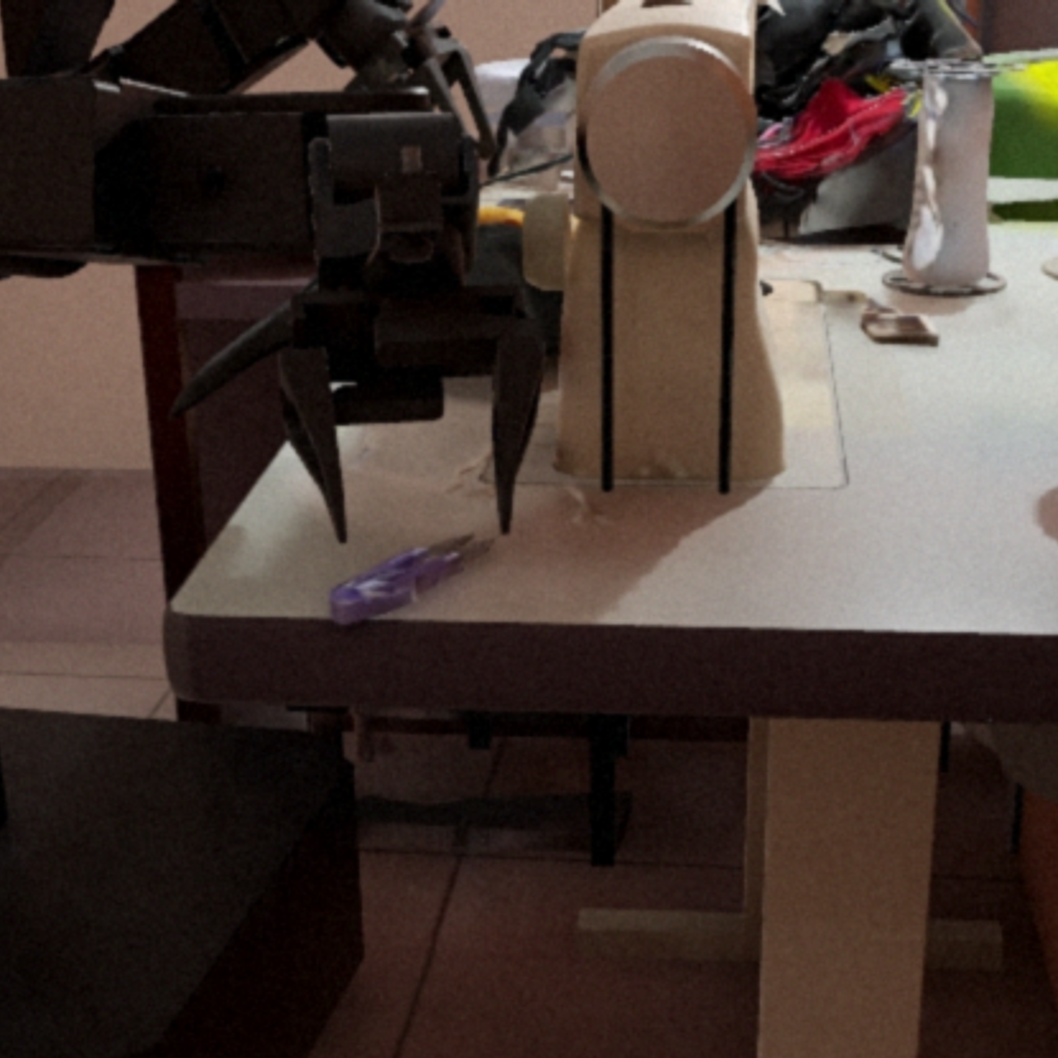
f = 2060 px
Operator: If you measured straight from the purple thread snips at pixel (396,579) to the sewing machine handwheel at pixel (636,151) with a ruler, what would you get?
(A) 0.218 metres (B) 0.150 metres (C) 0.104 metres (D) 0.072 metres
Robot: A
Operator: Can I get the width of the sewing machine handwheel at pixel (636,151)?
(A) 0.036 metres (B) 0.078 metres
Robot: B
